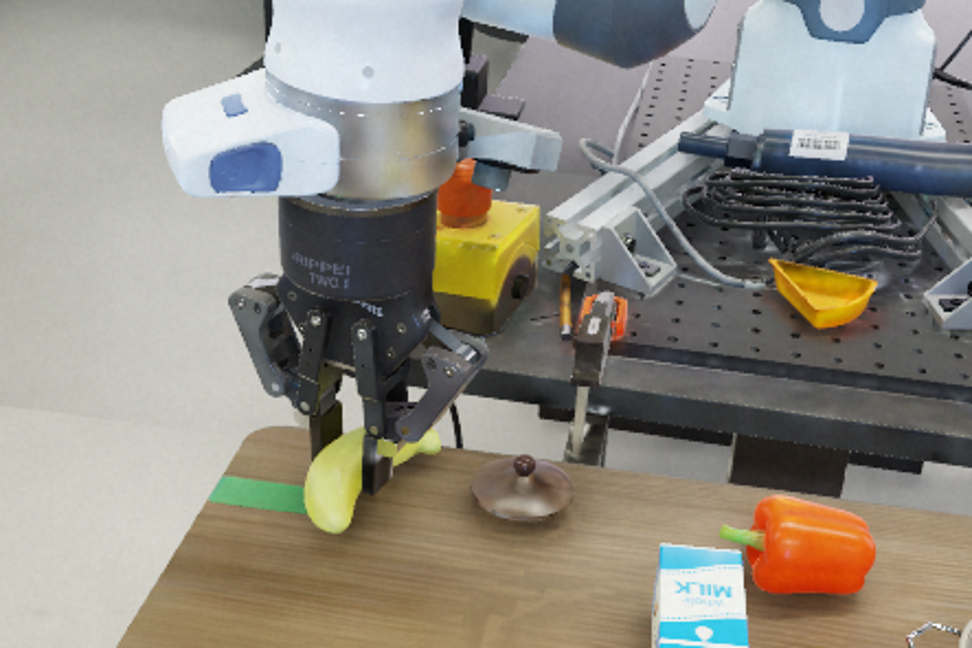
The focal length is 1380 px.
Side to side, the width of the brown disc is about 1.4 inches.
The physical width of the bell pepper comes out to 1.8 inches.
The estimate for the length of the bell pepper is 2.6 inches.
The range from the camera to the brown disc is 28.6 inches.
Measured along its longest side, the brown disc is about 2.2 inches.
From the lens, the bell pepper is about 26.2 inches away.
